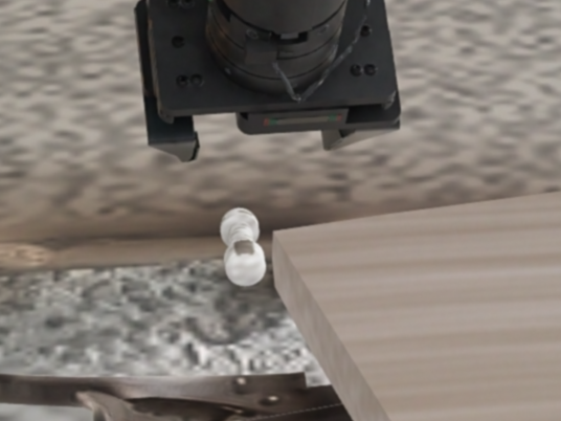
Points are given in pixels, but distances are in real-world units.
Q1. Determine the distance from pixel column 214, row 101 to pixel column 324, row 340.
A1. approx. 0.306 m

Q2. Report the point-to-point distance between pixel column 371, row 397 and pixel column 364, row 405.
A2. approx. 0.008 m

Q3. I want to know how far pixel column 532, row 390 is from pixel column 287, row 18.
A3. approx. 0.328 m

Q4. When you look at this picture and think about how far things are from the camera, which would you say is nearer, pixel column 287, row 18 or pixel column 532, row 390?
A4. pixel column 532, row 390

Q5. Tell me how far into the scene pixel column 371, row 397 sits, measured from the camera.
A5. approx. 0.974 m

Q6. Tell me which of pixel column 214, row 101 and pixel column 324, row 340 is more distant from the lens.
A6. pixel column 214, row 101

